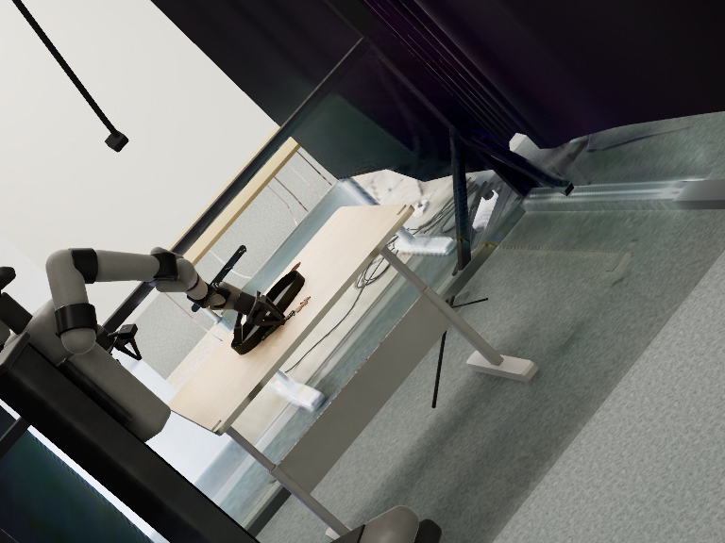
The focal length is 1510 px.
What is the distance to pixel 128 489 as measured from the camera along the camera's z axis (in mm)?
3619

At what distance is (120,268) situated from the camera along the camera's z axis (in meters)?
3.641

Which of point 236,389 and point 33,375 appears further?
point 236,389

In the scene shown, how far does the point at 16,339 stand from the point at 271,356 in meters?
0.720

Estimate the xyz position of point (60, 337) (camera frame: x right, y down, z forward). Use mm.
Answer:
(-710, 154, 3549)

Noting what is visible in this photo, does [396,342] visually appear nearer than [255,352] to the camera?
No

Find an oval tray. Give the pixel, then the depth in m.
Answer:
(284, 297), 4.220 m

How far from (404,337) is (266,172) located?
1358mm

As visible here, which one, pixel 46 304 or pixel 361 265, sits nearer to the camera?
pixel 46 304

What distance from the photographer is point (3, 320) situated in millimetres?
3613

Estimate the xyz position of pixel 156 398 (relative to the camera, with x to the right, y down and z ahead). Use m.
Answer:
(-0.508, 0.313, 3.712)

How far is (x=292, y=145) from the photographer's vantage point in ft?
18.372

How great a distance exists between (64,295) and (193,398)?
823 millimetres

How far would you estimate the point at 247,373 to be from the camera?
4045mm

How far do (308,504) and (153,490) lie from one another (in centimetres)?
82.0

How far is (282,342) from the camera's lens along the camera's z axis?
401.1cm

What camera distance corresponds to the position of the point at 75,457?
3.602 m

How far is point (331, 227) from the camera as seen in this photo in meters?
4.496
